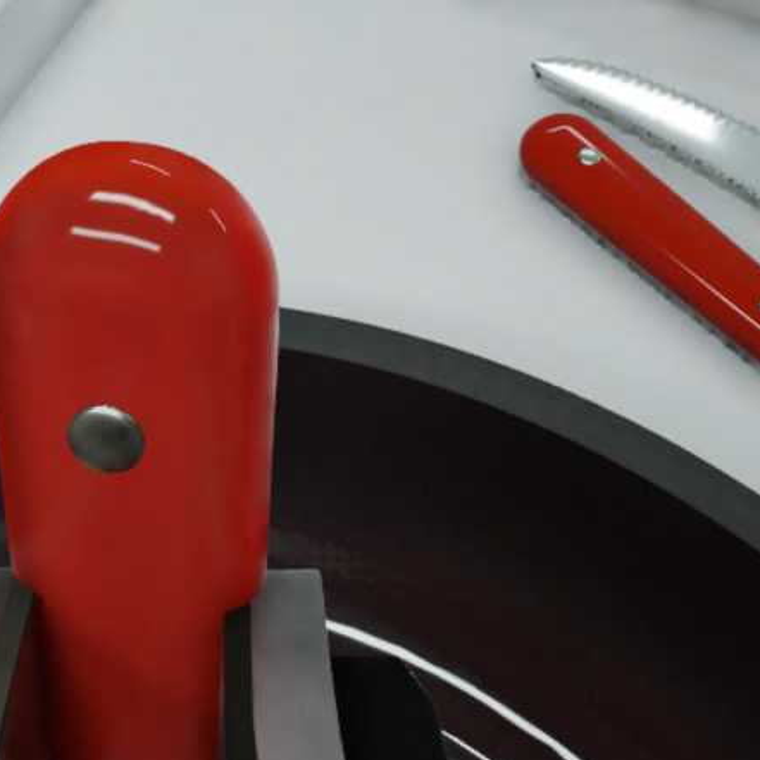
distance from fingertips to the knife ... 23.4 cm
